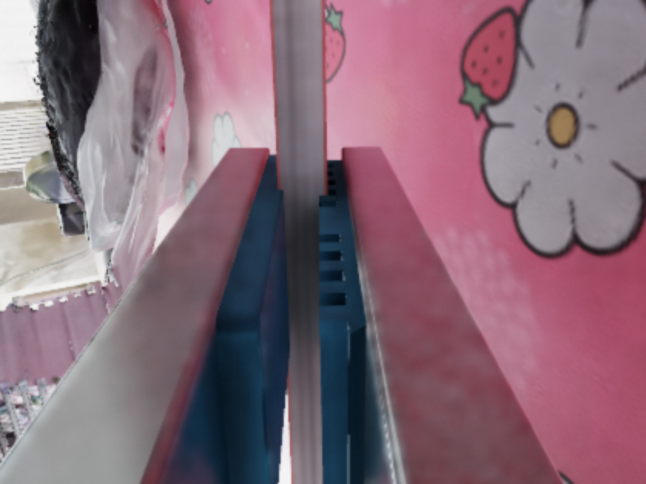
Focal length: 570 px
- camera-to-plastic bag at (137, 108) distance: 45.0 centimetres.
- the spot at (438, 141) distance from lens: 21.4 centimetres.
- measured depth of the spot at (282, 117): 6.3 centimetres.
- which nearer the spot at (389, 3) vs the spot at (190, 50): The spot at (389, 3).
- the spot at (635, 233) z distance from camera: 15.0 centimetres.
